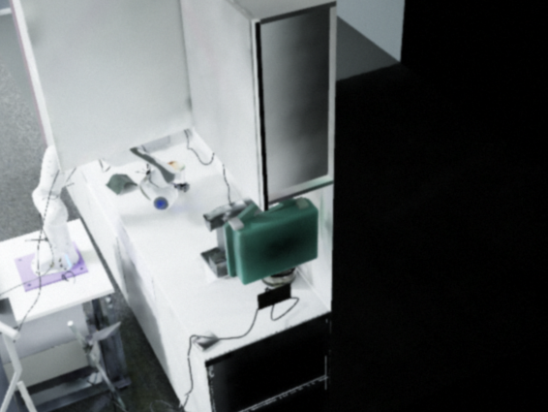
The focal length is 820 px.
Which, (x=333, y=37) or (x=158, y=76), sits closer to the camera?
(x=333, y=37)

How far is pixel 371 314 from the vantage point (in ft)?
15.211

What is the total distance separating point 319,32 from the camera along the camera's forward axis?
2656 millimetres

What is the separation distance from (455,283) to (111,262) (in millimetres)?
2007

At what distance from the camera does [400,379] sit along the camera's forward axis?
425.9 centimetres

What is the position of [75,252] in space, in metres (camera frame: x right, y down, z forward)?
(-0.959, 0.224, 3.955)

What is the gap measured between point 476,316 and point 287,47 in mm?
2526

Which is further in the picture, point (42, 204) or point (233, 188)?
point (233, 188)

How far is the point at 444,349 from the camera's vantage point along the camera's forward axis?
173.70 inches

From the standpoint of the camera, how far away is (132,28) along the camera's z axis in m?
2.984

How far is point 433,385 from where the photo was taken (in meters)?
4.221

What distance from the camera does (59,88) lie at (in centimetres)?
295.1

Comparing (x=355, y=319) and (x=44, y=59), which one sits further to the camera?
(x=355, y=319)

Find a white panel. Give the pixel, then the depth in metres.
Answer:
[94, 81], 3.013 metres

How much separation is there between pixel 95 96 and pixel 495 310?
2.683m

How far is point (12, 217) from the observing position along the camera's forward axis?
17.847ft

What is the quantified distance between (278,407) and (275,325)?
1.596 feet

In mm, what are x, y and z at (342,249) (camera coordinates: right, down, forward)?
(425, 271, 5086)
